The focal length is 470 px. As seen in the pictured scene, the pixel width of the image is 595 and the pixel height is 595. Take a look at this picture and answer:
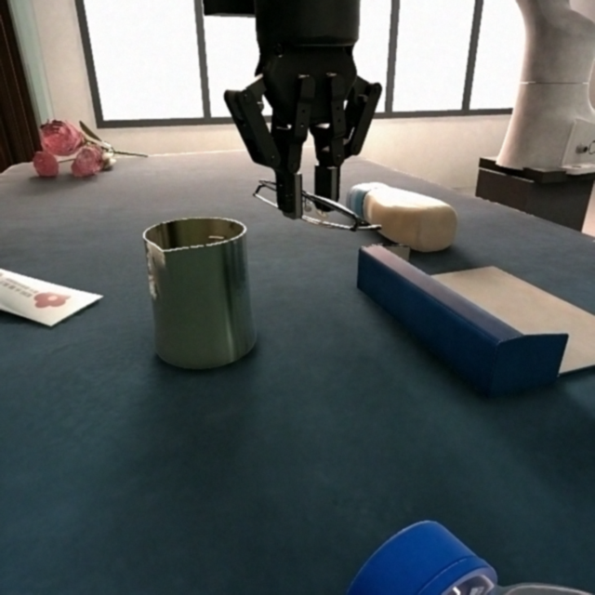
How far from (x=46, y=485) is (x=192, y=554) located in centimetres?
7.8

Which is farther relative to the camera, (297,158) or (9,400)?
(297,158)

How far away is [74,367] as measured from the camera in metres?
0.292

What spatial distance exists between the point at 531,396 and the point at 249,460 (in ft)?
0.520

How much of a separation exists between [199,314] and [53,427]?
0.094 metres

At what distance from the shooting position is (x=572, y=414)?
248 millimetres

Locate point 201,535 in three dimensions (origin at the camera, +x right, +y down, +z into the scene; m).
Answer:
(-0.037, 0.092, 0.184)

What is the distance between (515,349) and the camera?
250 mm

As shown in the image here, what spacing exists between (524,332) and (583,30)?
2.230ft

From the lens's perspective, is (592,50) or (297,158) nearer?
(297,158)

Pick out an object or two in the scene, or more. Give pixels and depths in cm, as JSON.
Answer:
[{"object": "yellow sauce bottle", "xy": [387, 210], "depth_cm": 49.1}, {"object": "pink flower bouquet", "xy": [68, 141], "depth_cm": 83.1}, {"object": "glasses", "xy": [327, 201], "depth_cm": 35.5}, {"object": "white toothpaste tube", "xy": [53, 303], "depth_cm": 36.3}, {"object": "metal cup", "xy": [190, 278], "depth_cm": 26.4}]

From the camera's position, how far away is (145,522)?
0.622 feet

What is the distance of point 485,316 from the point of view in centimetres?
27.1

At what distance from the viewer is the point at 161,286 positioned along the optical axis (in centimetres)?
27.2

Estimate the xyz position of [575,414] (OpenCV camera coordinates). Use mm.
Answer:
(145, 61, 248)

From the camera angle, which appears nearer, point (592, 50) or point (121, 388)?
point (121, 388)

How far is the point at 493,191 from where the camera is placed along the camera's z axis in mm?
900

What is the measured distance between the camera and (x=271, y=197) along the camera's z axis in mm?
708
